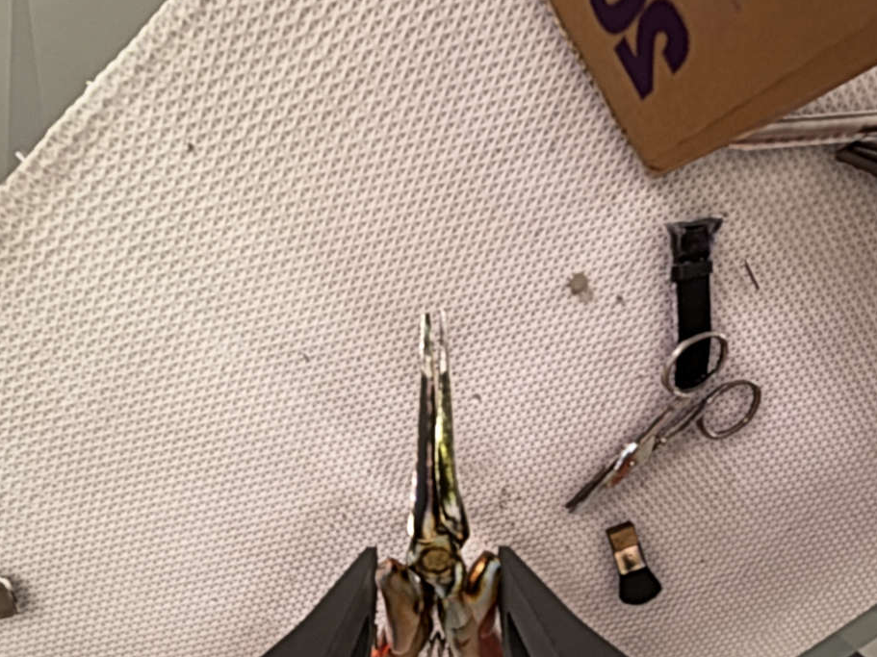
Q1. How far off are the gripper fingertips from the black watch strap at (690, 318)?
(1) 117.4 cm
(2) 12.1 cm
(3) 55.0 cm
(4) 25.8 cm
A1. 2

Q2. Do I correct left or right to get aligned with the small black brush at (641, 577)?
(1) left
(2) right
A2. 2

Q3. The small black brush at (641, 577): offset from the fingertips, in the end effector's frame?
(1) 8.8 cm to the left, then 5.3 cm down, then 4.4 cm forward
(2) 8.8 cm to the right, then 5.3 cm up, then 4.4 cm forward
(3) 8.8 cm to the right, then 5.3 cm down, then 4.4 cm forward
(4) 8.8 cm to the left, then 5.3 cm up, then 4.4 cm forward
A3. 3

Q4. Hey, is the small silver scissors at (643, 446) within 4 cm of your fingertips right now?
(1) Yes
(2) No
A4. 2

